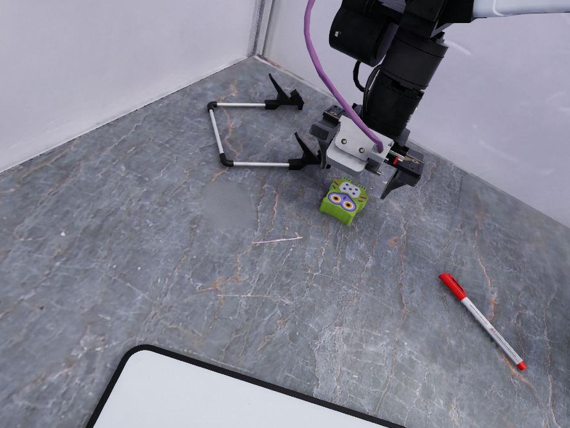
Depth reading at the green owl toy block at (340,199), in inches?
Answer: 22.9 in
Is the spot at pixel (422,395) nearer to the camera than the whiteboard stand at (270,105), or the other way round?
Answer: The spot at pixel (422,395)
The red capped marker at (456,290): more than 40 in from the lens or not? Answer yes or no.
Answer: No
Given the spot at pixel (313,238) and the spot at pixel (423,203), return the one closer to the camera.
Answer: The spot at pixel (313,238)
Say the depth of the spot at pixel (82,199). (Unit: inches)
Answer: 19.9 in
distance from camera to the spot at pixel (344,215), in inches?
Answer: 22.7 in
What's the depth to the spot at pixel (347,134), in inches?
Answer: 16.4 in
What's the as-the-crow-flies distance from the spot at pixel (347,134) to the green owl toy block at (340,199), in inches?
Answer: 6.9 in
